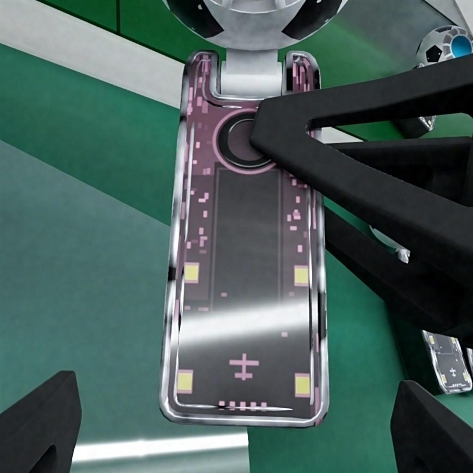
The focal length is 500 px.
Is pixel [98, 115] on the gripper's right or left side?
left
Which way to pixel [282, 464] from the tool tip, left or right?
right
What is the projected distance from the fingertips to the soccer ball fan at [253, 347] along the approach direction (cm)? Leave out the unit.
1.6
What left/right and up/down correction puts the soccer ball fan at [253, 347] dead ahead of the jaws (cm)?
right 0.4 and up 0.0
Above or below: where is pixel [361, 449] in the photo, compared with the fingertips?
below
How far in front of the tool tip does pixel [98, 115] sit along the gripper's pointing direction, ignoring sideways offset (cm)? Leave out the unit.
20.6
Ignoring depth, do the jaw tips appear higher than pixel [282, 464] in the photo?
yes
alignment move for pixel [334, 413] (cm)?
right 5.7 and down 15.6
